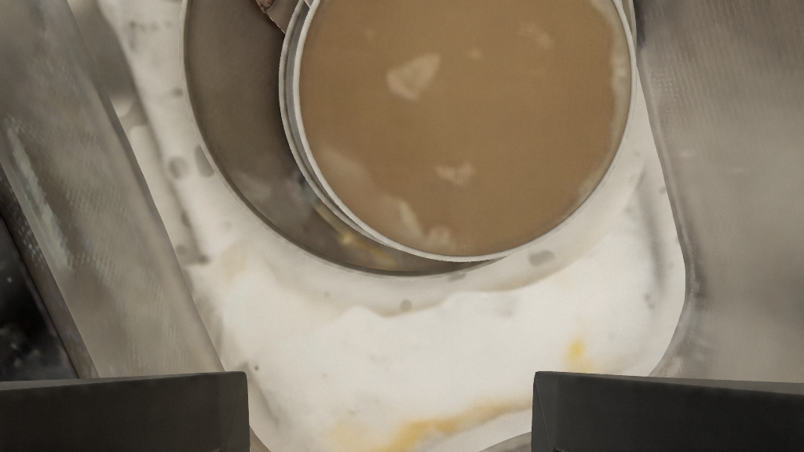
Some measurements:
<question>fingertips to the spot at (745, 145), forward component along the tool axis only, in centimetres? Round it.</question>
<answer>About 28cm</answer>
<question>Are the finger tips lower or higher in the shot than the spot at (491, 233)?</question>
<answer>Lower</answer>
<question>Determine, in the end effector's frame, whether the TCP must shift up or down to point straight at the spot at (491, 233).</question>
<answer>Down</answer>
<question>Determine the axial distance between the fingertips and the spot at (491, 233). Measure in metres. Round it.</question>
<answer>About 0.26m</answer>
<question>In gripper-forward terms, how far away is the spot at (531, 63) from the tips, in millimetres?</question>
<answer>About 259mm</answer>
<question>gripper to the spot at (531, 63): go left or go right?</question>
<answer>Right</answer>
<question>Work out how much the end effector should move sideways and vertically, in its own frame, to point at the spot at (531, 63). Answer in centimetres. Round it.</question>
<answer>7cm right, then 6cm up</answer>
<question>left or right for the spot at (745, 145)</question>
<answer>Right</answer>
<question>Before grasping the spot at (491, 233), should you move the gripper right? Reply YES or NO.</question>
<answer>YES</answer>
